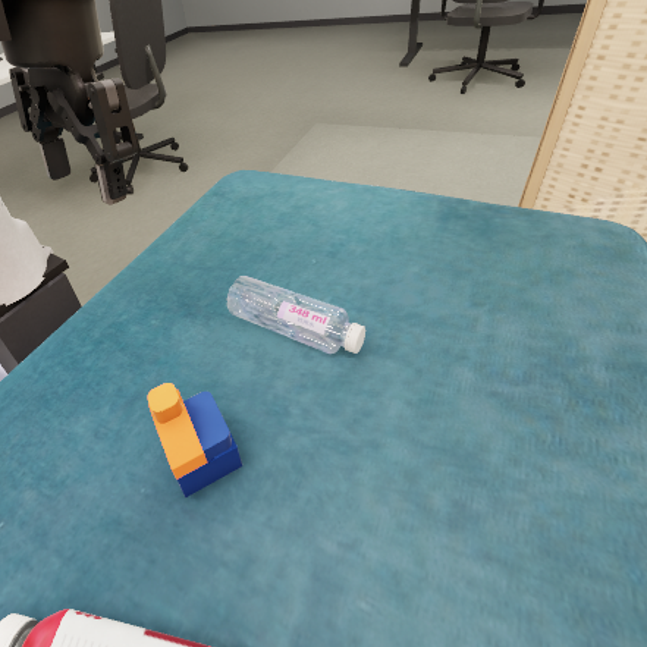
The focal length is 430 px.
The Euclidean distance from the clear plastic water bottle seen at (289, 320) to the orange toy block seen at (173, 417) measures 19cm.
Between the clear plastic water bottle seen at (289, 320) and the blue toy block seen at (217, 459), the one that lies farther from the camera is the clear plastic water bottle.
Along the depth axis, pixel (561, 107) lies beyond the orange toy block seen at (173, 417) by 44cm.
